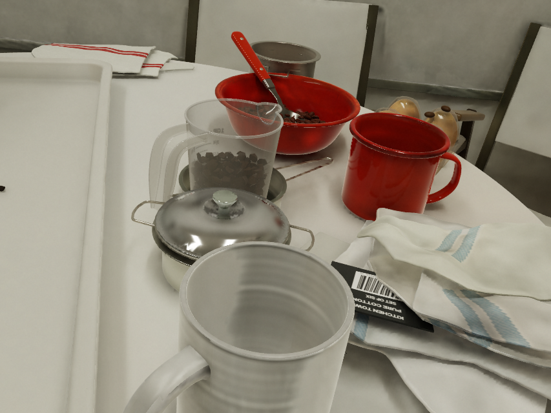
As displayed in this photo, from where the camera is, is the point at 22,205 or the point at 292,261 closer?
the point at 292,261

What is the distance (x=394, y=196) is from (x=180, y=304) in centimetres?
28.0

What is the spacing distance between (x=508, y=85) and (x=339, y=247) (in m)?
1.112

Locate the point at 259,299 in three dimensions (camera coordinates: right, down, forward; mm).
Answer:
(-9, 52, 298)

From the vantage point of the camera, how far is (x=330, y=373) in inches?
9.30

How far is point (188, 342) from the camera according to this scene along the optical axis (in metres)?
0.231

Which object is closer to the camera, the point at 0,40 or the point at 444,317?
the point at 444,317

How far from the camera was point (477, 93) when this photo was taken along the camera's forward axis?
55.71 inches

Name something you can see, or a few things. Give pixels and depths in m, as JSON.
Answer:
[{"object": "clear measuring cup", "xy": [232, 150], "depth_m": 0.419}, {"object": "red mug", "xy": [377, 150], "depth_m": 0.447}]

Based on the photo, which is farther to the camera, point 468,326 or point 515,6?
point 515,6

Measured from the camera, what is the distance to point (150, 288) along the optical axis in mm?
381

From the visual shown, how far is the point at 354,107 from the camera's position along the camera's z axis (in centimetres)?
59.5

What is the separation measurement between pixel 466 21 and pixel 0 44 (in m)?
1.172

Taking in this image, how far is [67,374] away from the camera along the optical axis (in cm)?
30.2

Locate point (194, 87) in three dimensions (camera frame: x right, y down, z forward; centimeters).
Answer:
(-11.4, -16.8, 74.5)

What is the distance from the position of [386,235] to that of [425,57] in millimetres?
1139

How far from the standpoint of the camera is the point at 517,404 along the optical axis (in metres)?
0.290

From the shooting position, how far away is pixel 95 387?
10.57 inches
